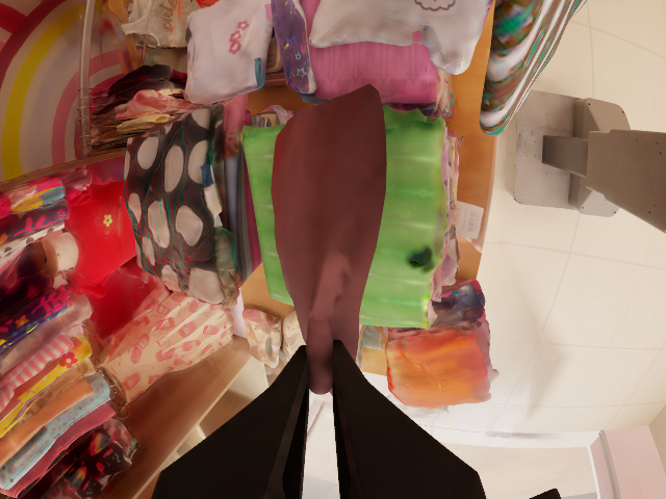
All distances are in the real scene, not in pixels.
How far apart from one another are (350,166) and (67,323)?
2.354 feet

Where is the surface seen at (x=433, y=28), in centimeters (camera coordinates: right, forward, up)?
(9.7, 21.9, 21.3)

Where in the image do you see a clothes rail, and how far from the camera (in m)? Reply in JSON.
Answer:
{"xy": [86, 40], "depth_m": 0.421}

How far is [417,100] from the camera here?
0.260m

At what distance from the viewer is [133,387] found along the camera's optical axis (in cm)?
71.7

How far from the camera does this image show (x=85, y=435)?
1.484 feet

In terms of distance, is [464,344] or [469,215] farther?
[464,344]

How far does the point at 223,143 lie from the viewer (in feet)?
0.939

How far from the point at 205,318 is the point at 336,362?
1.019m

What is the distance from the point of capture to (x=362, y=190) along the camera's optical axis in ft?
0.318

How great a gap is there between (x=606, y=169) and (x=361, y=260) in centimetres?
80.7

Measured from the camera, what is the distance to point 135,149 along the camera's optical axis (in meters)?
0.328

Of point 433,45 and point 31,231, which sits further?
point 31,231

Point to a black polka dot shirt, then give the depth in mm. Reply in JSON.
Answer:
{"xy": [191, 207], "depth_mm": 266}

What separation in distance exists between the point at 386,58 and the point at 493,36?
23.4 centimetres

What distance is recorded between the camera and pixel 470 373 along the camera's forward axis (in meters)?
0.433

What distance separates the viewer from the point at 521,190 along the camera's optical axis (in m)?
1.077

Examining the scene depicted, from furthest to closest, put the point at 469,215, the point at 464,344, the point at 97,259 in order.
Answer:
the point at 97,259 → the point at 464,344 → the point at 469,215

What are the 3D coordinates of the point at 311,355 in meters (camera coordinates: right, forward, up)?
(-0.007, 0.094, -0.035)

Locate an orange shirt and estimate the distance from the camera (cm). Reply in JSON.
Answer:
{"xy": [446, 360], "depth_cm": 44.4}
